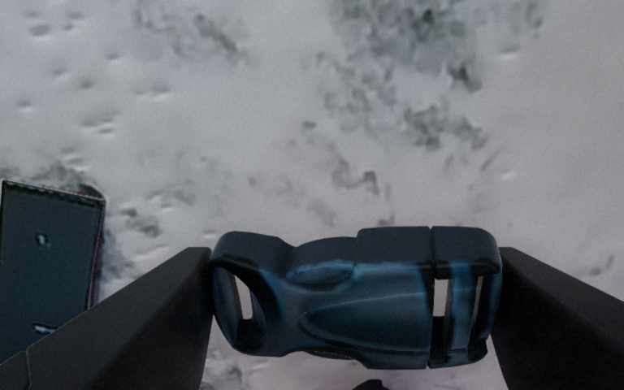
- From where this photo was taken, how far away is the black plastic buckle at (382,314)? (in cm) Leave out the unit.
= 7.2
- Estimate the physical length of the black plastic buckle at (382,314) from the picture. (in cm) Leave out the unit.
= 4.6
